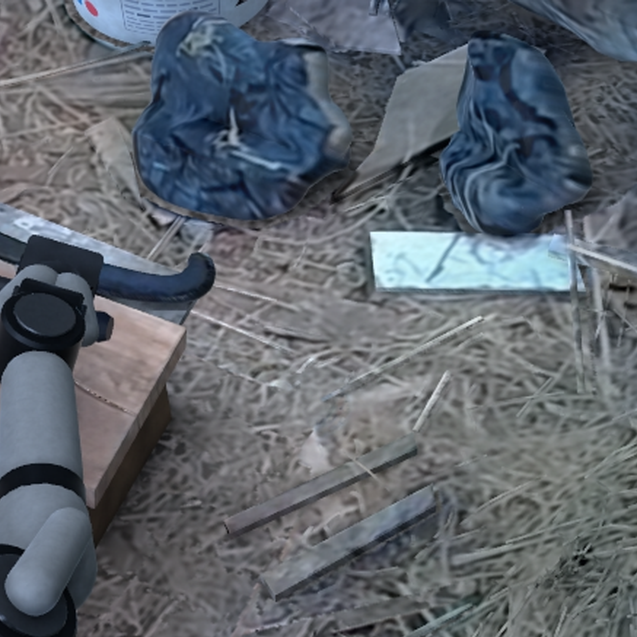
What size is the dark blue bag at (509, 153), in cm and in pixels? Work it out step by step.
True size: about 22.1 cm
Edge pixels: (469, 38), (536, 228)
Apparent size = sqrt((536 - 469)^2 + (228 - 38)^2) = 201 px
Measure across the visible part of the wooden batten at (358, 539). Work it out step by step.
True size: about 19.0 cm
Edge pixels: (267, 588), (435, 499)
Apparent size = sqrt((435 - 267)^2 + (588 - 499)^2) = 190 px
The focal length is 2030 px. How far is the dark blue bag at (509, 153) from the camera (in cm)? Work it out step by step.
Distance from the camera = focal length * true size / apparent size = 2030 * 22.1 / 201 = 223.2 cm
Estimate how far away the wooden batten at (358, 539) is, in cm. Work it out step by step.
Distance from the camera = focal length * true size / apparent size = 2030 * 19.0 / 190 = 203.0 cm
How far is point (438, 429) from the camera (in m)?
2.070
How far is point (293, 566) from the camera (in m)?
1.948
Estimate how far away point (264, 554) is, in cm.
197.2
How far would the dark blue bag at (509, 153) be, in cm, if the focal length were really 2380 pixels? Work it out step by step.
Distance from the camera = focal length * true size / apparent size = 2380 * 22.1 / 201 = 261.7 cm
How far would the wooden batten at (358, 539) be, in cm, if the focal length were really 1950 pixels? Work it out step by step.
Distance from the camera = focal length * true size / apparent size = 1950 * 19.0 / 190 = 195.0 cm
